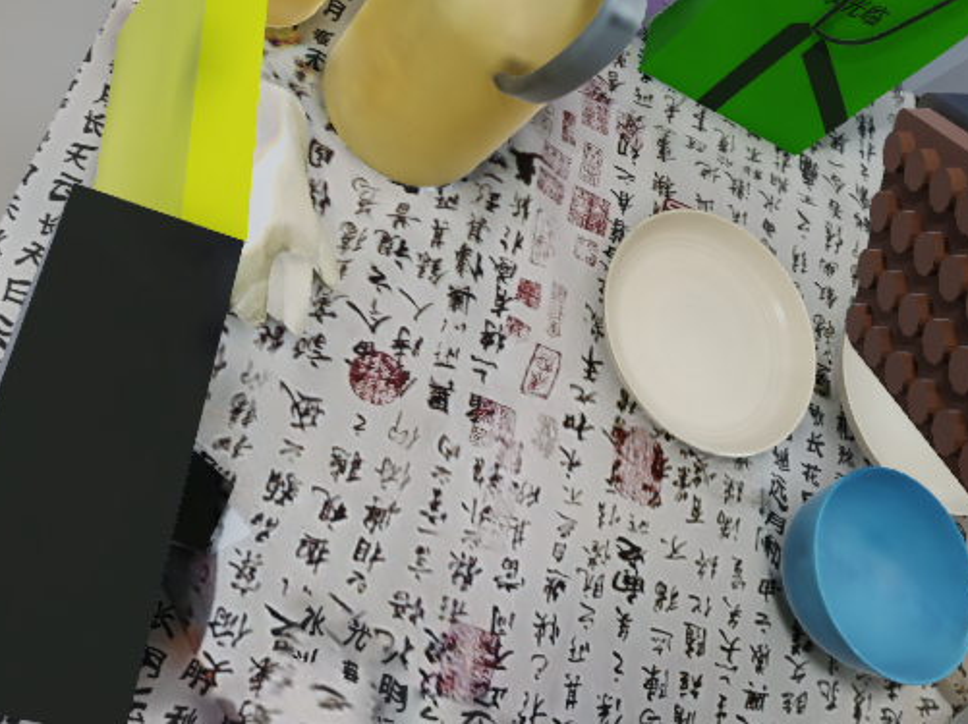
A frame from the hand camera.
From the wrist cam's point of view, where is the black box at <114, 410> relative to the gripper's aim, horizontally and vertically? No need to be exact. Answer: 4 inches left and 8 inches down.
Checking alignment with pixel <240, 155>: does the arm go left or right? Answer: It's left for pixel <240, 155>.
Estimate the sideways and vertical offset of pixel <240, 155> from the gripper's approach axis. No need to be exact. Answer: Shift 3 inches left and 5 inches down.
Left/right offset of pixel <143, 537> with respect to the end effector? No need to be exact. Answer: Estimate: 4 inches left.
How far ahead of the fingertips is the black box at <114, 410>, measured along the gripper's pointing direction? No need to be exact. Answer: 11 inches in the pointing direction.
